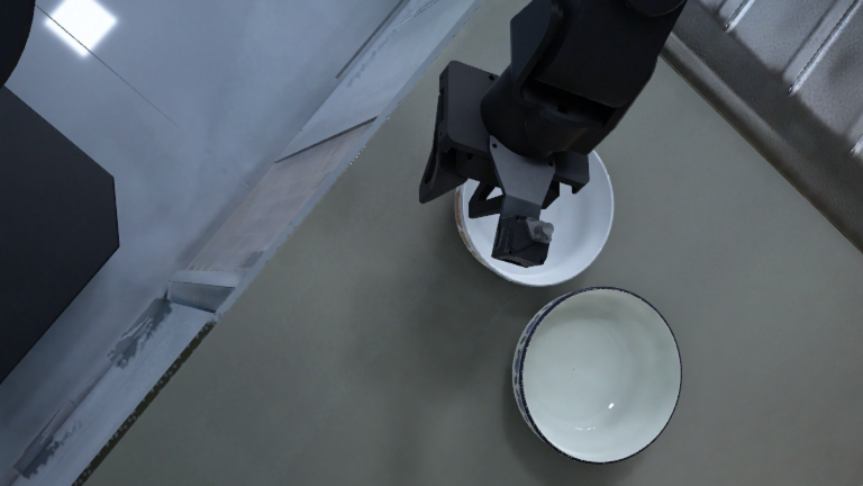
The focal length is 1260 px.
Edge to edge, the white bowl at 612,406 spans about 15.6 cm.
